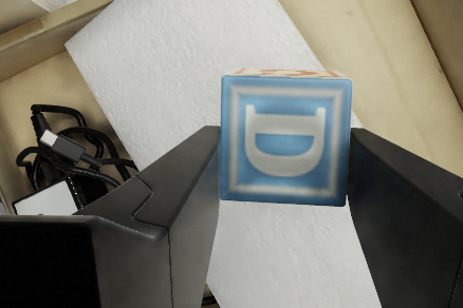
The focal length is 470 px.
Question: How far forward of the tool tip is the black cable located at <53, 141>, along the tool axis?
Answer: 12.3 cm

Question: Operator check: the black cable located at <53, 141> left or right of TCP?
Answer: Left

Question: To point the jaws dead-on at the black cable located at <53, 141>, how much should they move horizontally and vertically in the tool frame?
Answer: 11.0 cm to the left, then 6.3 cm down

